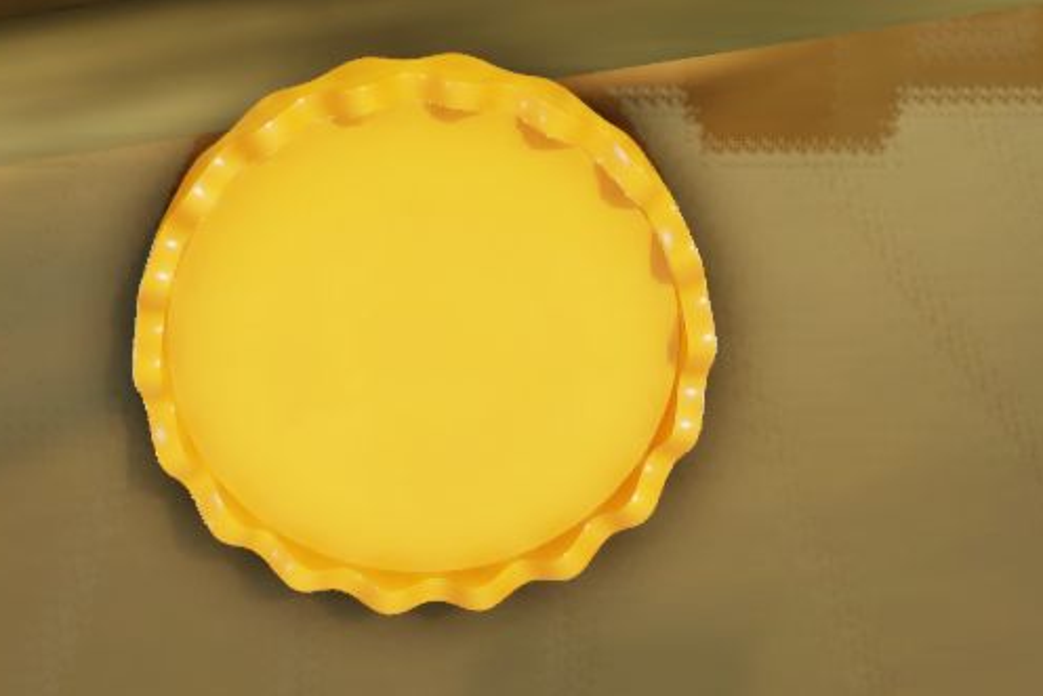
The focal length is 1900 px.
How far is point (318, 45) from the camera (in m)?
0.11
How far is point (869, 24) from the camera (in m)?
0.10
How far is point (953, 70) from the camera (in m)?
0.11
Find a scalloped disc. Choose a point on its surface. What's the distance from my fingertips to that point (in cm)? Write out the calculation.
Where the fingertips would meet: at (402, 643), depth: about 6.9 cm
Scalloped disc: at (442, 299), depth: about 10.6 cm
Forward = object depth - fingertip depth = 10.6 - 6.9 = 3.7 cm
Right of the fingertips: about 0.3 cm
Down from the fingertips: about -1.1 cm
Total distance = sqrt(forward^2 + right^2 + down^2) = sqrt(3.7^2 + 0.3^2 + (-1.1)^2) = 3.9 cm
